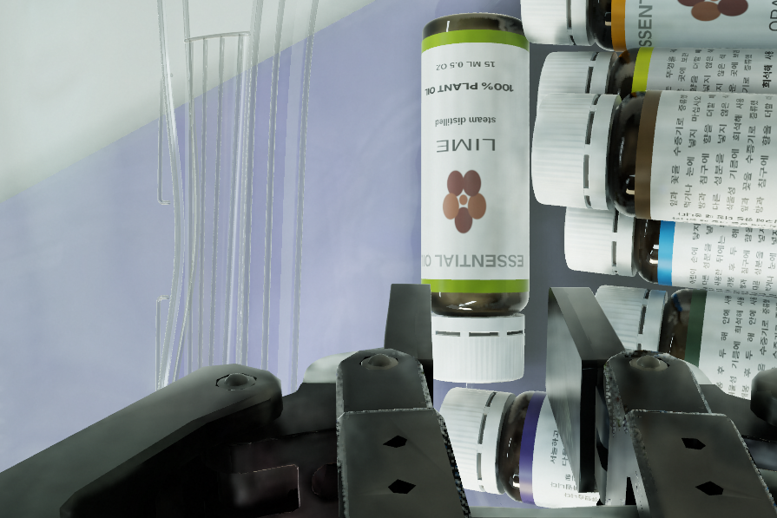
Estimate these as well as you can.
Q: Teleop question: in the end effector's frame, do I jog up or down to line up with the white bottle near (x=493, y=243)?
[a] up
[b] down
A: [a] up
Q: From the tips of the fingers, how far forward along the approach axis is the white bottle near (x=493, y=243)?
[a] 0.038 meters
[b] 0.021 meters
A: [b] 0.021 meters
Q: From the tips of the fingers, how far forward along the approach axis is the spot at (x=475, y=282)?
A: 0.018 meters
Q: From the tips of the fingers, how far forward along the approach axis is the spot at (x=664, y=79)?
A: 0.017 meters
